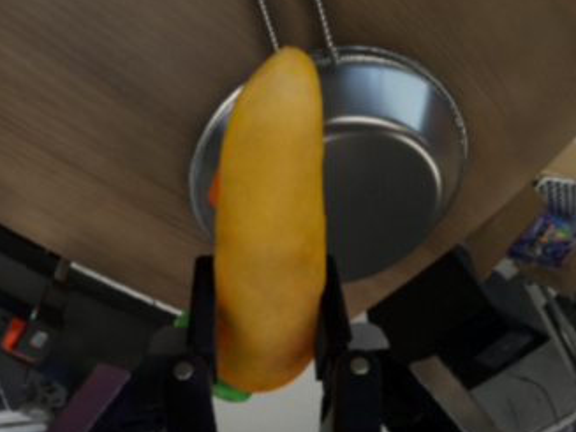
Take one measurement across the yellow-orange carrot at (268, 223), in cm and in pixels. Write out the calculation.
Real size ≈ 3.0 cm
Edge pixels: (215, 225), (325, 222)
Apparent size = √((325 - 215)² + (225 - 222)²) = 110 px
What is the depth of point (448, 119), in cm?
16.2
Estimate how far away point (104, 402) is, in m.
0.085
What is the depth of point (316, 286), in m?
0.111
